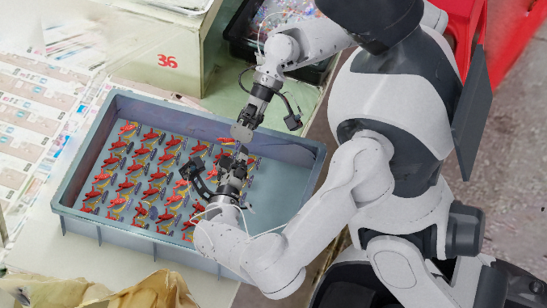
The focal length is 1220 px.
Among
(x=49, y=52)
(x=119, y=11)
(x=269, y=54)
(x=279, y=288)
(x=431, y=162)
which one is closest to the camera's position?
(x=279, y=288)

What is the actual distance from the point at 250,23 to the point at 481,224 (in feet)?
3.234

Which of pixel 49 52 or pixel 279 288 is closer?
pixel 279 288

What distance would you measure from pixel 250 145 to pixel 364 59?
64.4 centimetres

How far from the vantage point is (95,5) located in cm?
324.1

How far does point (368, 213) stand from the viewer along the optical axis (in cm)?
293.8

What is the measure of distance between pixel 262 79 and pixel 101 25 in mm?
551

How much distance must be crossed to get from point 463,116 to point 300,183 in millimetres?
686

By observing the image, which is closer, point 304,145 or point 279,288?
point 279,288

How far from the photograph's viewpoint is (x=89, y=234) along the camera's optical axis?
3.092m

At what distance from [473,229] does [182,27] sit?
0.918 metres

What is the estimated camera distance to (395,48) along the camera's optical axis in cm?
257.8

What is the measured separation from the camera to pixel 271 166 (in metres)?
3.240

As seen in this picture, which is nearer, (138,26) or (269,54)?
(269,54)

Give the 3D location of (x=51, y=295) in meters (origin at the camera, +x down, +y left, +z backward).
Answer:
(0.338, 0.532, -2.903)

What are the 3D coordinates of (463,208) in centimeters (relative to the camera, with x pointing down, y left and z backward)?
(13.3, -46.4, -299.4)

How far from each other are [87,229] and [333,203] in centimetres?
81.5

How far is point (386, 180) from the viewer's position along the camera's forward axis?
8.476 ft

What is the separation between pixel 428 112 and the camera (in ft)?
8.606

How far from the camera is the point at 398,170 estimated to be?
2746 millimetres

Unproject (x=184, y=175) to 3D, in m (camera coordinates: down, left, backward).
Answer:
(0.049, 0.209, -2.869)

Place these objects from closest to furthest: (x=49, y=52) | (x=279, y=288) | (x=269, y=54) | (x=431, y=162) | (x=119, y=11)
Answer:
(x=279, y=288) → (x=431, y=162) → (x=269, y=54) → (x=119, y=11) → (x=49, y=52)

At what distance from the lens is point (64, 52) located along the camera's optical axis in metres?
3.442
